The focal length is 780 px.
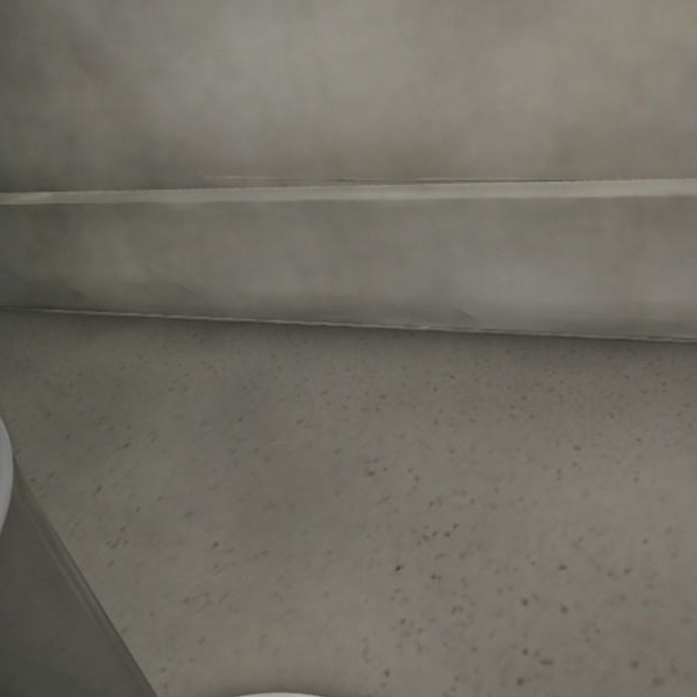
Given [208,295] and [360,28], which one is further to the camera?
[208,295]

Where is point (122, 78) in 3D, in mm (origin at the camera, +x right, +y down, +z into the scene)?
(-158, -187, 558)

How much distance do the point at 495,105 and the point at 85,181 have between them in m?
0.326

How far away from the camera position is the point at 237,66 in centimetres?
52.6

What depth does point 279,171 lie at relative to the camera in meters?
0.565

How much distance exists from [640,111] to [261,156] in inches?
9.79

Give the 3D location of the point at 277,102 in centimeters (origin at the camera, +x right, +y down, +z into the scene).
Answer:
(-4.7, -16.3, 53.3)

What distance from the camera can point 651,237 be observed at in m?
0.474

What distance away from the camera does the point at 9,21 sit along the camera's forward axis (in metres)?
0.557

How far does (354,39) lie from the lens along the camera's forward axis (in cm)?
49.2

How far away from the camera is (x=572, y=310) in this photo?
52.1 cm

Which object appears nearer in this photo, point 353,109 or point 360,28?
point 360,28

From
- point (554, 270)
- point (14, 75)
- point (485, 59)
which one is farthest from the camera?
point (14, 75)

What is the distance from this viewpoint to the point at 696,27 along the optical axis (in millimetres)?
433

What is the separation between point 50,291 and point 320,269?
0.838 ft

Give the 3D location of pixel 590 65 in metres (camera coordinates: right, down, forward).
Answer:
(0.137, -0.160, 0.460)

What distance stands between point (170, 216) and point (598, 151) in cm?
29.6

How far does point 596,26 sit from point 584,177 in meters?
0.089

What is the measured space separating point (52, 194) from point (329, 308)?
23.9 centimetres

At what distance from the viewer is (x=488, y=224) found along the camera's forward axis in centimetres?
50.2

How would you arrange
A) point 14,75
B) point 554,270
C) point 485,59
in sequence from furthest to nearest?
point 14,75, point 554,270, point 485,59

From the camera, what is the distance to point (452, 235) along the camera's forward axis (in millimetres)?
514
